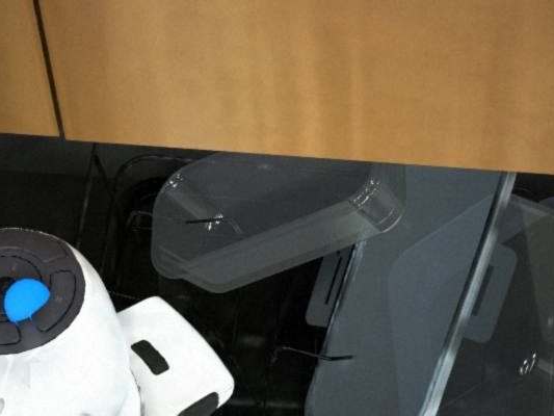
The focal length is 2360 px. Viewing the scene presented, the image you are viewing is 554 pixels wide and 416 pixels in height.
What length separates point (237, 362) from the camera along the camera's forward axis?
155.1cm

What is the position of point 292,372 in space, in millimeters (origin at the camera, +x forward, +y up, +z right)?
(1545, -108, 10)

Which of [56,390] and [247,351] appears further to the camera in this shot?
[247,351]

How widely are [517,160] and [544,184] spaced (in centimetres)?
56.9

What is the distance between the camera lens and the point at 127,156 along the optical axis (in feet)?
5.316

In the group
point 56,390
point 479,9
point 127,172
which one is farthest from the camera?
point 127,172

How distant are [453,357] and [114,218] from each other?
29.8 cm

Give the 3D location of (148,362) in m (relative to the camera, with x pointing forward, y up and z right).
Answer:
(1.147, -0.075, -0.063)

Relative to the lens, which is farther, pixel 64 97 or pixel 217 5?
pixel 64 97

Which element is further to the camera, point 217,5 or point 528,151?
point 528,151

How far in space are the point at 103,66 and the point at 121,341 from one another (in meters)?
0.132

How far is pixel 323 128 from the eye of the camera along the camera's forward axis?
102.7 cm

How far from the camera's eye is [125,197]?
1.579 m

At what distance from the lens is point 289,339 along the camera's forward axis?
61.34 inches

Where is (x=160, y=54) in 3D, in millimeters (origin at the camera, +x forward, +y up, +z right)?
(991, 64, -49)

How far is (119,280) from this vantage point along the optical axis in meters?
1.549

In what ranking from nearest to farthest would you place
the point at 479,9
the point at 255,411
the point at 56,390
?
the point at 479,9 < the point at 56,390 < the point at 255,411

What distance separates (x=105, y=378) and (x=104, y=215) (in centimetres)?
59.3

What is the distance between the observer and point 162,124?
1.037 metres

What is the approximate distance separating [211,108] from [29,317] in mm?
120

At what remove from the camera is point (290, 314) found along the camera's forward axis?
61.71 inches

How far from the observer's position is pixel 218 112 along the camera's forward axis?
1025 millimetres

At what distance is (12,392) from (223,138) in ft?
0.483
